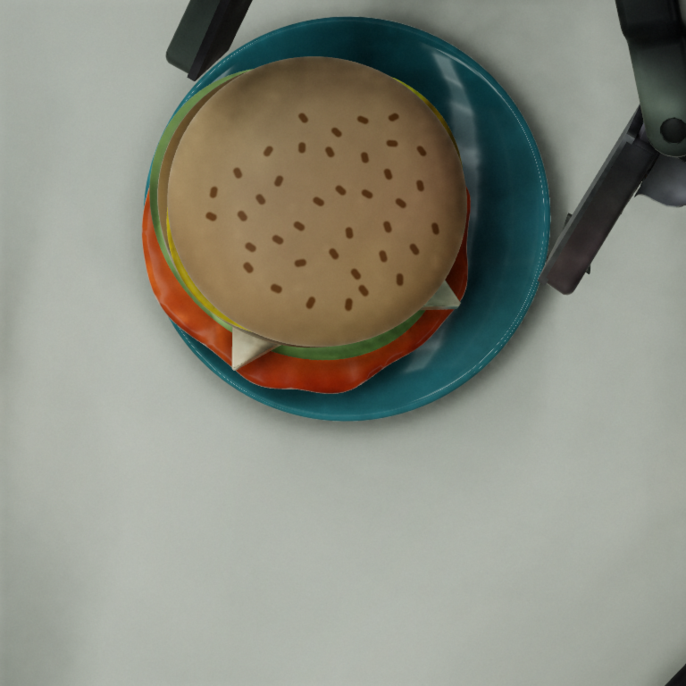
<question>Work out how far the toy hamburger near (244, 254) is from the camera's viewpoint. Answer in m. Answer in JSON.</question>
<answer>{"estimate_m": 0.441}</answer>
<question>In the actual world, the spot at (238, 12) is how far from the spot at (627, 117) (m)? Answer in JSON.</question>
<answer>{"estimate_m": 0.123}</answer>
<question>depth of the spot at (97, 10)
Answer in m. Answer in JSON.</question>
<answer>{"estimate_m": 0.513}</answer>
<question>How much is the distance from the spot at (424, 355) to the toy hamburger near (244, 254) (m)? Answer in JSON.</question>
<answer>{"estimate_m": 0.076}</answer>
